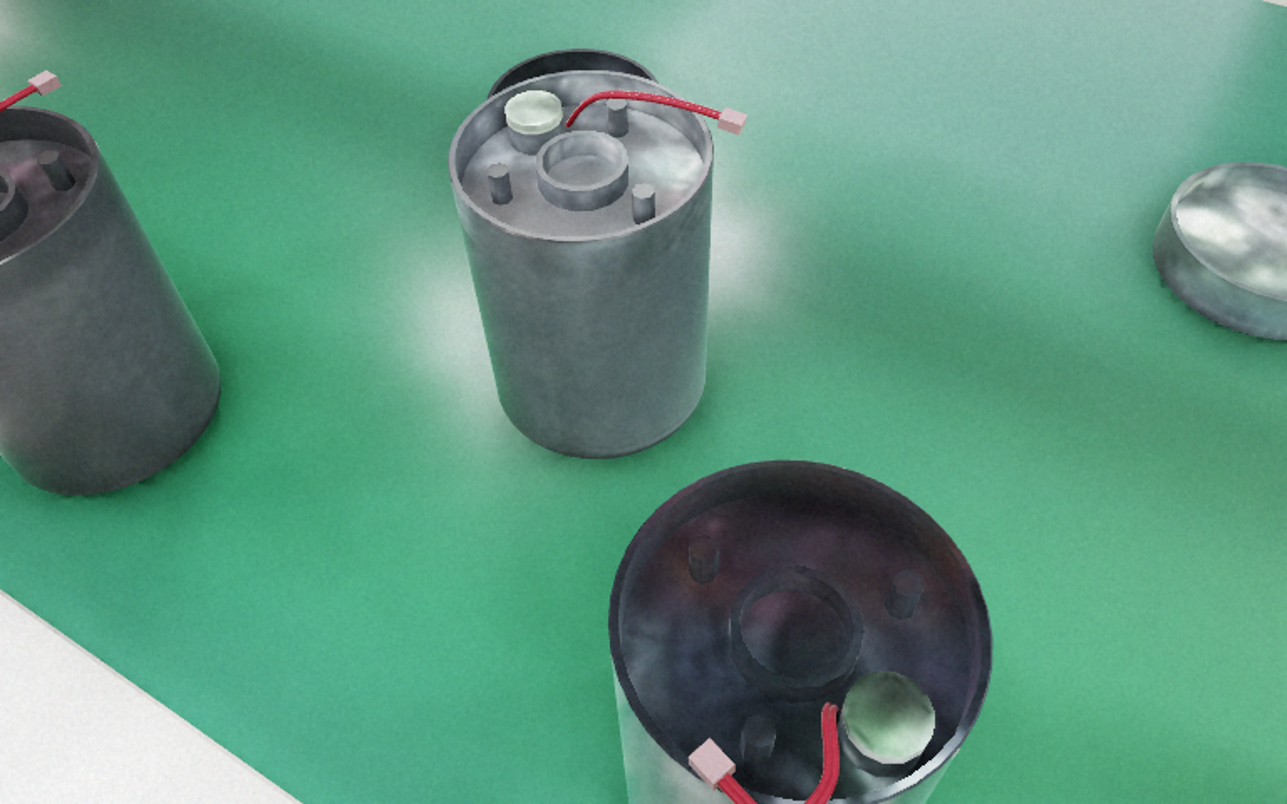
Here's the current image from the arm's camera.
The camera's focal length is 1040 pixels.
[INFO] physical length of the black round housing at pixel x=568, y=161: 97 mm.
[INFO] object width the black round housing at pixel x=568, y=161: 58 mm.
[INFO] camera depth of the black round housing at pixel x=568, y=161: 241 mm.
